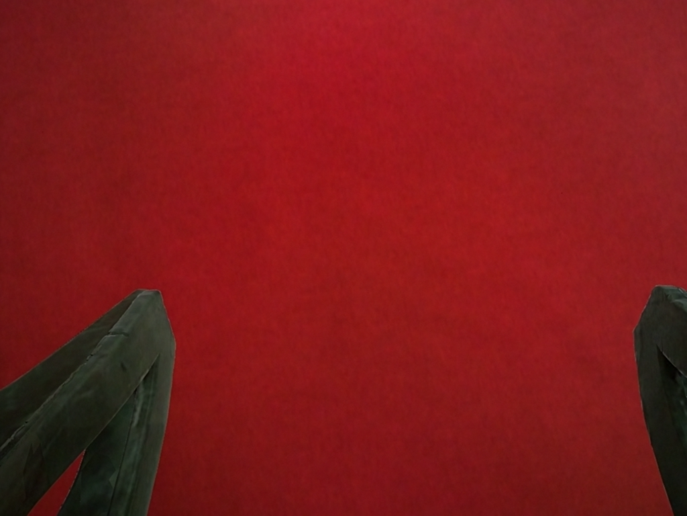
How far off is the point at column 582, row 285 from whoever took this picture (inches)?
12.1 inches
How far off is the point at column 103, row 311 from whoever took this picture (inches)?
12.0 inches
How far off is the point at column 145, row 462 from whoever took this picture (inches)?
3.8 inches
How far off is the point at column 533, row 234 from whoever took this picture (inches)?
12.3 inches
